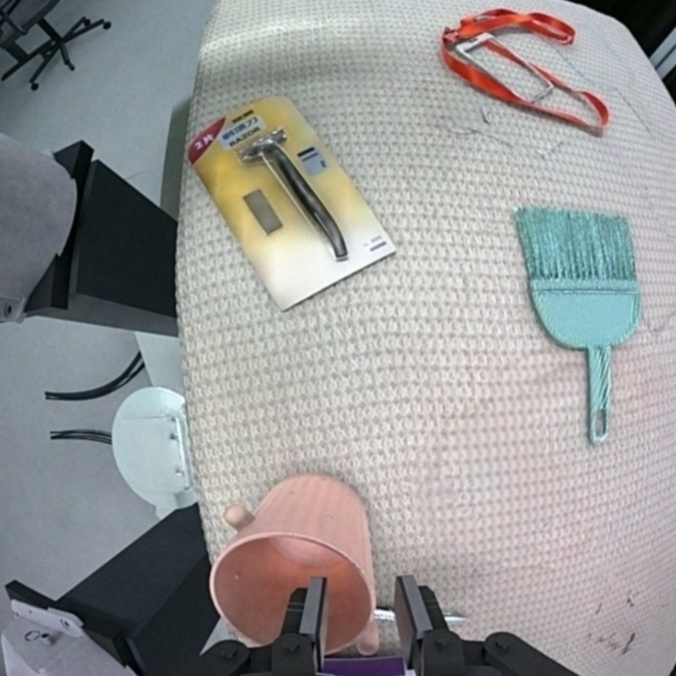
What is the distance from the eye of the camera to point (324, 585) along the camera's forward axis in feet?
0.358

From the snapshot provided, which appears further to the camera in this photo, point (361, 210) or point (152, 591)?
point (152, 591)

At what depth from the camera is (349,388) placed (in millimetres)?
229

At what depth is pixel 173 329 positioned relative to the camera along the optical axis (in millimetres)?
562

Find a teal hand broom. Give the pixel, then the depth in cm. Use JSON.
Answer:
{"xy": [586, 246], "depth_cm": 22.3}

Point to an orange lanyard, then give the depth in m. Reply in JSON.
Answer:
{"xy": [495, 53], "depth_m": 0.238}

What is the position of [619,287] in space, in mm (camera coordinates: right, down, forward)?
(226, -44, 215)

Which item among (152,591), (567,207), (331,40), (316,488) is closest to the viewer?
(316,488)

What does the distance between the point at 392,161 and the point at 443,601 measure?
1.136 ft

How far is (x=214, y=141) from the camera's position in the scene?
247mm

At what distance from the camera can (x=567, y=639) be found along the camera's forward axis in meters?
0.196

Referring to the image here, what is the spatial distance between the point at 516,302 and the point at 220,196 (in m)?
0.233

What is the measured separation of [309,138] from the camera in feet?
0.794

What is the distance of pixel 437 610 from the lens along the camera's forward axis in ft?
0.307

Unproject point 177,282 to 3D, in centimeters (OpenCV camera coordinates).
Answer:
(-12.1, -4.3, 24.2)

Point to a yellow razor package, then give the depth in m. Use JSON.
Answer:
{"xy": [295, 241], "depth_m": 0.236}

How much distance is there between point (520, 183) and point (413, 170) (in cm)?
8.8

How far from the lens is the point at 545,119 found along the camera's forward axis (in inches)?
9.30

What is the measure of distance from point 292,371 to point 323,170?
0.148 meters

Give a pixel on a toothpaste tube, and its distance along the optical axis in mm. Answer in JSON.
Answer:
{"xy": [379, 673], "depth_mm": 182}

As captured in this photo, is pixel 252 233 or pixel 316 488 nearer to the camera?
pixel 316 488
